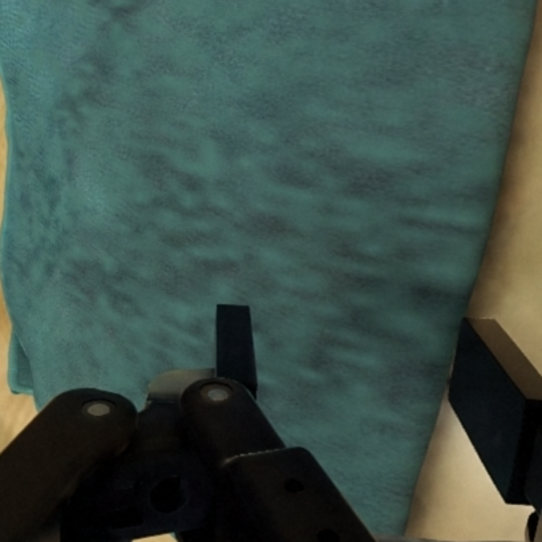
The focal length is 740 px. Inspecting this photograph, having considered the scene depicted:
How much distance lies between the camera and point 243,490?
92 millimetres

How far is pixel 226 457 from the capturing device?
10.3 cm

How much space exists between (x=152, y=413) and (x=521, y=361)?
0.073 m

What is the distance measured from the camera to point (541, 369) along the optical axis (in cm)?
18.9

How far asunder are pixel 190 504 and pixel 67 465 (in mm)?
27

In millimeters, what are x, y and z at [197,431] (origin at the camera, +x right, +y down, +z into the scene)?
(-11, 24, 110)

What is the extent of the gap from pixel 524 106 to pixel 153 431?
0.118 m

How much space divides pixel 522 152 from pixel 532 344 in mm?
48

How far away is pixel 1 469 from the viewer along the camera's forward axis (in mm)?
96

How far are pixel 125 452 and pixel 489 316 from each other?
0.377 feet

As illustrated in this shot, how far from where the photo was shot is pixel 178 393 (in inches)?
5.10

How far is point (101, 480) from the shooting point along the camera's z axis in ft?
0.365

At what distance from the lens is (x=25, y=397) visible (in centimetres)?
33.8

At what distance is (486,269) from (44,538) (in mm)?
134

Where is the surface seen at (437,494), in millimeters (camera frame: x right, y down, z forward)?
(47, 63, 216)

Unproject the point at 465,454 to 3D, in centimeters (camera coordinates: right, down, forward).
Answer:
(5.2, 5.0, 20.7)

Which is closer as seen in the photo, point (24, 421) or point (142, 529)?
point (142, 529)

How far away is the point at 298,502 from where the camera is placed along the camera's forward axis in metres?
0.089

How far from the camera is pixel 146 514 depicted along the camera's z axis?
0.380 feet
